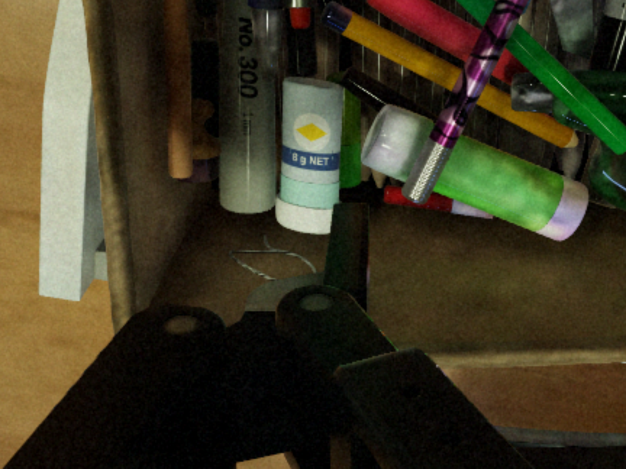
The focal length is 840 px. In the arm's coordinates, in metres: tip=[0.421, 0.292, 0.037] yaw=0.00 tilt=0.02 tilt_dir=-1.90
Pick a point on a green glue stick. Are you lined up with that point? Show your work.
Green glue stick: pixel (512, 187)
Where the gripper would land: (467, 95)
Offset right in the picture ≈ 0.013 m
Offset up in the picture ≈ -0.023 m
Picture right, in the arm's axes = (cos(yaw), sin(yaw)) = (cos(0.00), sin(0.00)) = (1.000, 0.000)
Picture up, in the arm's axes = (-sin(yaw), cos(yaw)) = (0.000, 1.000)
Move = offset right × picture right + offset up × picture up = 0.013 × (1.000, 0.000) + (-0.023) × (0.000, 1.000) = (0.013, -0.023) m
New position = tip + move = (0.421, 0.292) + (0.013, -0.023) = (0.434, 0.269) m
Length of the move = √(0.013² + (-0.023)²) = 0.026 m
Lined up (within 0.02 m)? 0.026 ≥ 0.02, so no
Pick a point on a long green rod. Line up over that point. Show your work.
Long green rod: pixel (551, 73)
Where the gripper would land: (467, 95)
Offset right in the picture ≈ 0.020 m
Offset up in the picture ≈ 0.015 m
Picture right, in the arm's axes = (cos(yaw), sin(yaw)) = (cos(0.00), sin(0.00)) = (1.000, 0.000)
Picture up, in the arm's axes = (-sin(yaw), cos(yaw)) = (0.000, 1.000)
Move = offset right × picture right + offset up × picture up = 0.020 × (1.000, 0.000) + 0.015 × (0.000, 1.000) = (0.020, 0.015) m
New position = tip + move = (0.421, 0.292) + (0.020, 0.015) = (0.441, 0.307) m
Length of the move = √(0.020² + 0.015²) = 0.025 m
Already lined up (within 0.02 m)? 0.025 ≥ 0.02, so no
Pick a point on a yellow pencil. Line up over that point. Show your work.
Yellow pencil: pixel (416, 58)
Where the gripper would land: (467, 95)
Offset right in the picture ≈ -0.017 m
Offset up in the picture ≈ 0.013 m
Picture right, in the arm's axes = (cos(yaw), sin(yaw)) = (cos(0.00), sin(0.00)) = (1.000, 0.000)
Picture up, in the arm's axes = (-sin(yaw), cos(yaw)) = (0.000, 1.000)
Move = offset right × picture right + offset up × picture up = -0.017 × (1.000, 0.000) + 0.013 × (0.000, 1.000) = (-0.017, 0.013) m
New position = tip + move = (0.421, 0.292) + (-0.017, 0.013) = (0.404, 0.305) m
Length of the move = √((-0.017)² + 0.013²) = 0.021 m
Already lined up (within 0.02 m)? 0.021 ≥ 0.02, so no
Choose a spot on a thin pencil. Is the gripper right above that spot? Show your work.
Thin pencil: pixel (494, 35)
Where the gripper would land: (467, 95)
Offset right in the picture ≈ 0.003 m
Offset up in the picture ≈ 0.027 m
Picture right, in the arm's axes = (cos(yaw), sin(yaw)) = (cos(0.00), sin(0.00)) = (1.000, 0.000)
Picture up, in the arm's axes = (-sin(yaw), cos(yaw)) = (0.000, 1.000)
Move = offset right × picture right + offset up × picture up = 0.003 × (1.000, 0.000) + 0.027 × (0.000, 1.000) = (0.003, 0.027) m
New position = tip + move = (0.421, 0.292) + (0.003, 0.027) = (0.424, 0.319) m
Length of the move = √(0.003² + 0.027²) = 0.027 m
Lined up (within 0.02 m)? 0.027 ≥ 0.02, so no
